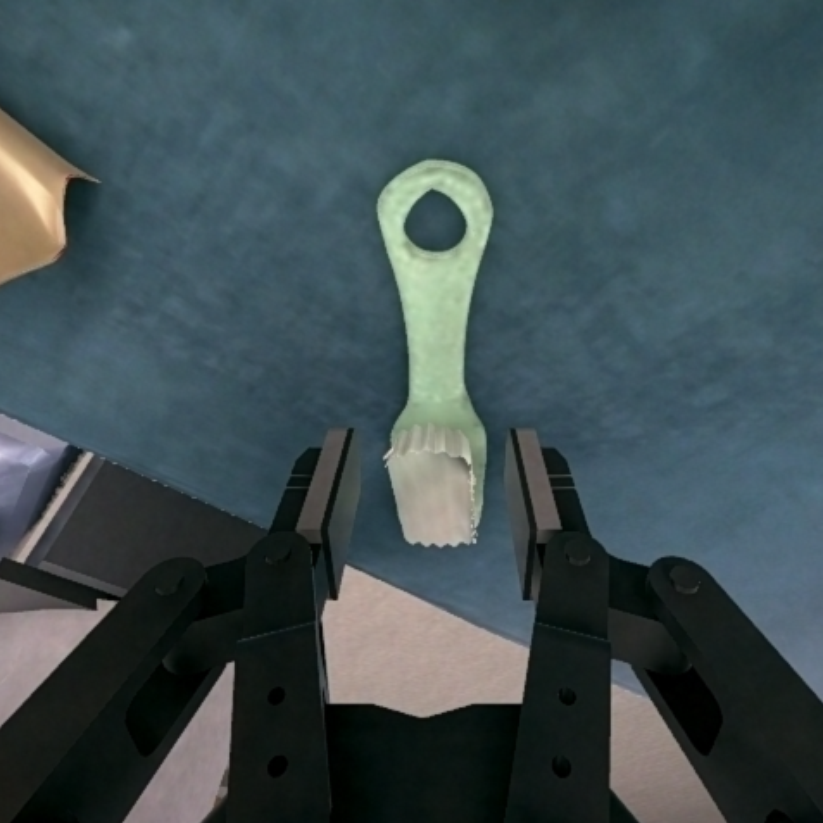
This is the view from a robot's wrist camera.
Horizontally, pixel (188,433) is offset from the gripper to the left.
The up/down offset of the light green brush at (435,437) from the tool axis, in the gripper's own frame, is 2 cm down.
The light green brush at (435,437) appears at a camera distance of 19 cm.
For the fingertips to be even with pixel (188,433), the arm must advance 5 cm.
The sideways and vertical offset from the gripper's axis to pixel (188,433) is 9 cm left and 3 cm down.
